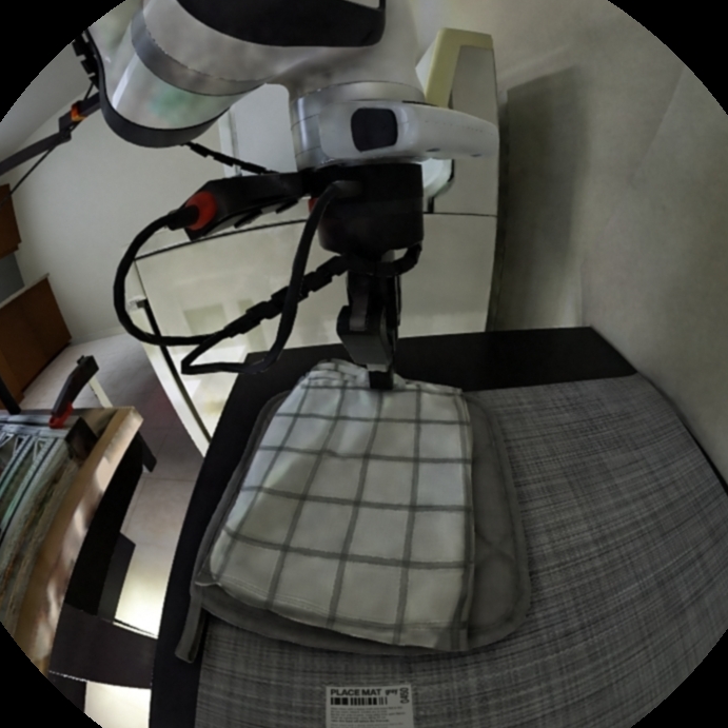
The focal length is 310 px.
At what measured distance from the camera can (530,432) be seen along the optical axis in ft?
0.763

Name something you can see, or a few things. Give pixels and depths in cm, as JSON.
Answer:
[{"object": "grey cloth", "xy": [490, 510], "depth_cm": 17.0}, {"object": "white checked towel", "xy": [348, 461], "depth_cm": 20.9}]

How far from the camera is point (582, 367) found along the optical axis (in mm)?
302

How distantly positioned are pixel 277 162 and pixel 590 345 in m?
1.178

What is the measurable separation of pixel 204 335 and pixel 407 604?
0.180 m

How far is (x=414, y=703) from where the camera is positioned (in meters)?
0.084

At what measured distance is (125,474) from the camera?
29.4 cm

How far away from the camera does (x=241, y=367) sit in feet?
0.405

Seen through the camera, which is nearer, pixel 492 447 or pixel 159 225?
pixel 159 225

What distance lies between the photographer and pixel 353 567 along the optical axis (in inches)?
5.68

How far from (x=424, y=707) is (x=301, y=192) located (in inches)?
11.94

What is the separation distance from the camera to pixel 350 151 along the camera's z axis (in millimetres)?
128

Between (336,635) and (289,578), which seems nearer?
(336,635)

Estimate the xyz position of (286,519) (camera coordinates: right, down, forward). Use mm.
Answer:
(-50, 99, 172)

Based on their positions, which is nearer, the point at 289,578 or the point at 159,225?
the point at 159,225

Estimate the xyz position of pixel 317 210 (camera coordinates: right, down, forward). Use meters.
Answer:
(-0.018, -0.058, 0.105)

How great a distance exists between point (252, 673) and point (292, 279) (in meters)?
0.204

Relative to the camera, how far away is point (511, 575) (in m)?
0.132
